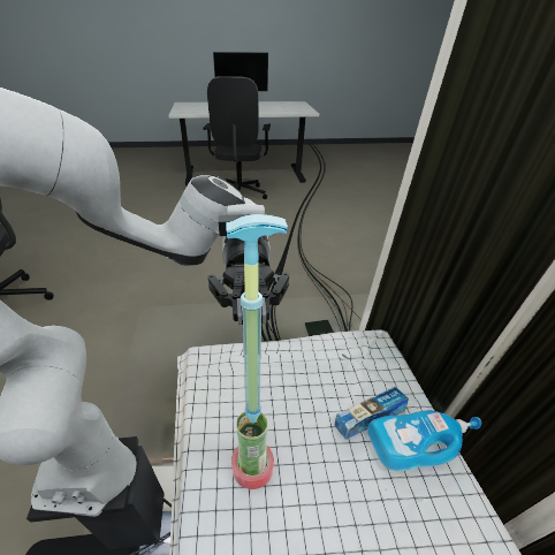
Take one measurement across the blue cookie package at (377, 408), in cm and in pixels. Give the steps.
Actual span ≈ 21.8 cm
Edge pixels: (336, 429), (405, 395)
Span in the image = √((405 - 336)² + (429 - 395)²) = 77 px
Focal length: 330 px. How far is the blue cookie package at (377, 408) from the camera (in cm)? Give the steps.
Distance from the camera = focal length × actual span / span in the image = 330 × 21.8 / 77 = 93.4 cm
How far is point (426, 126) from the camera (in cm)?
106.7
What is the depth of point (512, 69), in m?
0.84
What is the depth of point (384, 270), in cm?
144.1
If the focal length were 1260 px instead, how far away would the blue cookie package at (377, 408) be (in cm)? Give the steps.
Distance from the camera = focal length × actual span / span in the image = 1260 × 21.8 / 77 = 356.7 cm
